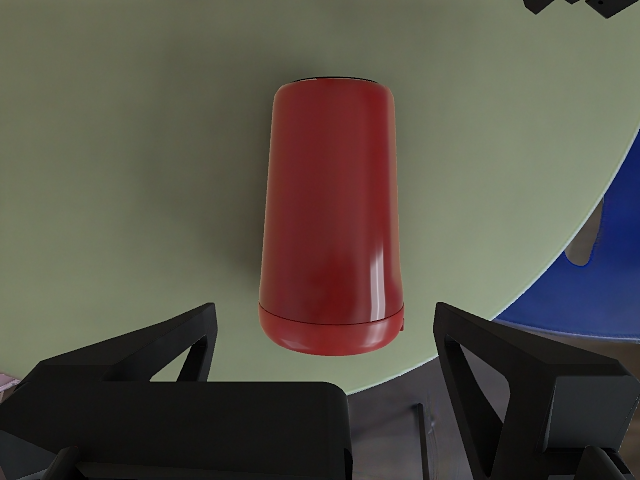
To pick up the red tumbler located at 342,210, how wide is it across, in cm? 7.1 centimetres
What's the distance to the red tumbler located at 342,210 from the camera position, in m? 0.199 metres
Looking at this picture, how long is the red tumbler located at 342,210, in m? 0.121 metres
